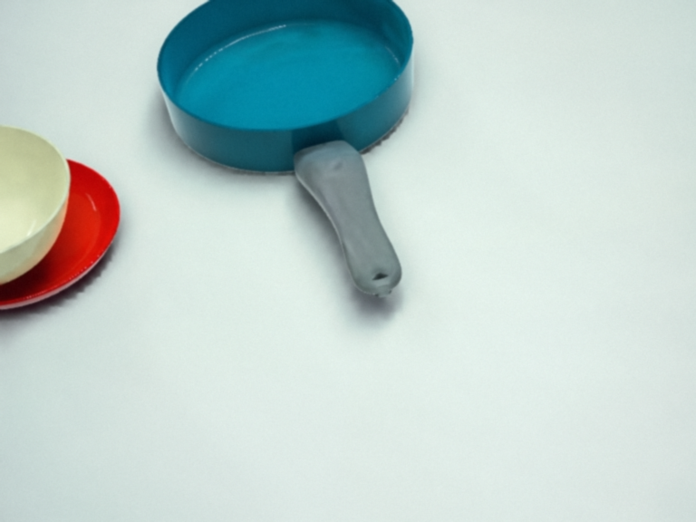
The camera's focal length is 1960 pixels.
How distant is the spot at pixel column 499, row 162 from the blue frying pan @ column 228, row 82? Reply in plain English. -> Straight-line distance, the blue frying pan @ column 228, row 82 to the spot at pixel column 499, row 162: 13.8cm.
i need the depth for the blue frying pan @ column 228, row 82
Answer in a sentence. -> The blue frying pan @ column 228, row 82 is at a depth of 88.7cm.
Compute the depth of the spot at pixel column 627, row 37 in camera coordinates. Answer in a sentence. -> From where the picture was taken, the spot at pixel column 627, row 37 is about 88.4cm away.
Quick one: depth of the spot at pixel column 507, row 237? Answer in a sentence. -> Seen from the camera, the spot at pixel column 507, row 237 lies at a depth of 79.2cm.
Please determine how far apart the spot at pixel column 529, row 224 and the spot at pixel column 163, row 70 are. Answer in a sentence. -> The direct distance between the spot at pixel column 529, row 224 and the spot at pixel column 163, row 70 works out to 18.4cm.
Under 200cm from the camera, the spot at pixel column 600, row 143? Answer yes or no. -> yes
Estimate the distance that separates the spot at pixel column 218, row 463 and the spot at pixel column 507, row 237. Answer in a sentence. -> From the spot at pixel column 218, row 463 to the spot at pixel column 507, row 237 it is 15.9cm.
Range to the spot at pixel column 163, row 70? Answer in a sentence. -> In this image, the depth of the spot at pixel column 163, row 70 is roughly 86.6cm.
